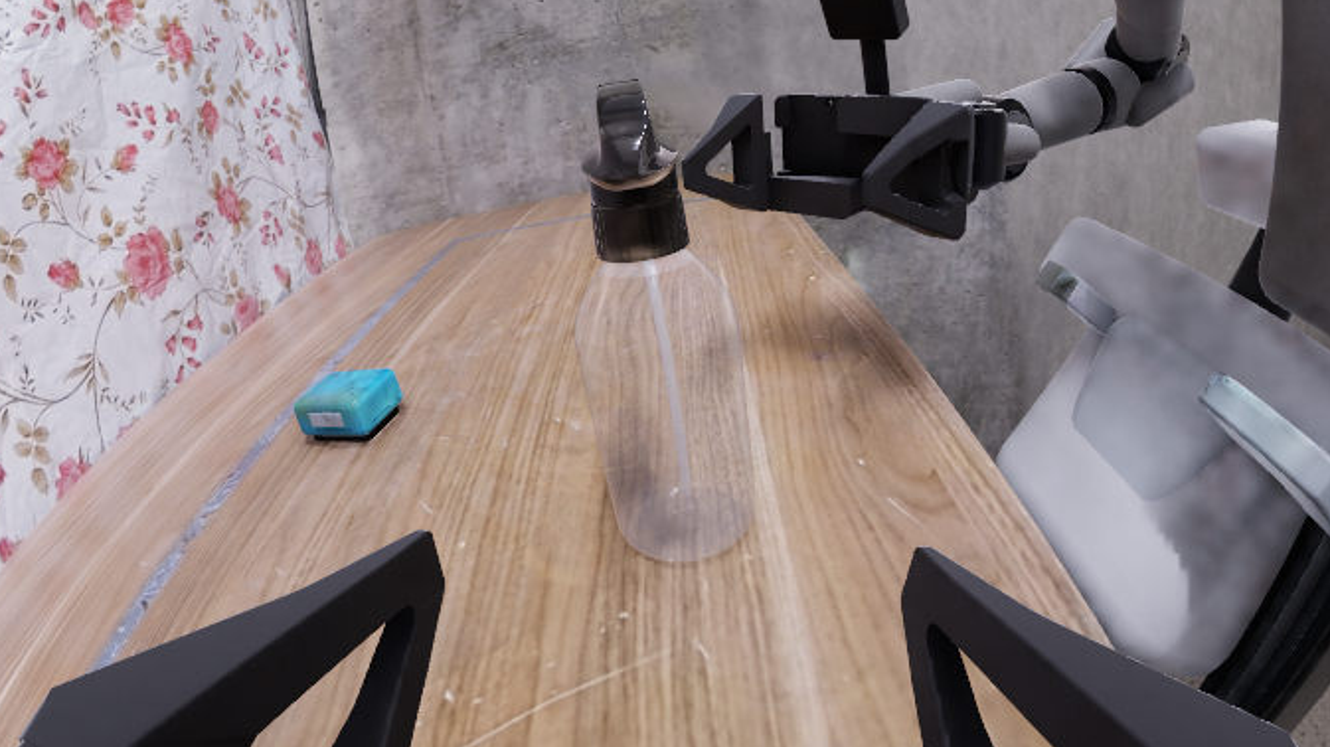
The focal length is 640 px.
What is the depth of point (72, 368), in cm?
39.7
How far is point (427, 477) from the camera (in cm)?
33.2
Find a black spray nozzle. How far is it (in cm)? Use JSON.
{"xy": [649, 210], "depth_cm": 19.1}
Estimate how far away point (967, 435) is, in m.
0.313
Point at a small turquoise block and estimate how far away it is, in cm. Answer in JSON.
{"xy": [374, 394], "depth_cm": 37.2}
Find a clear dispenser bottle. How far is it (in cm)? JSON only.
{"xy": [657, 356], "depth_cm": 20.2}
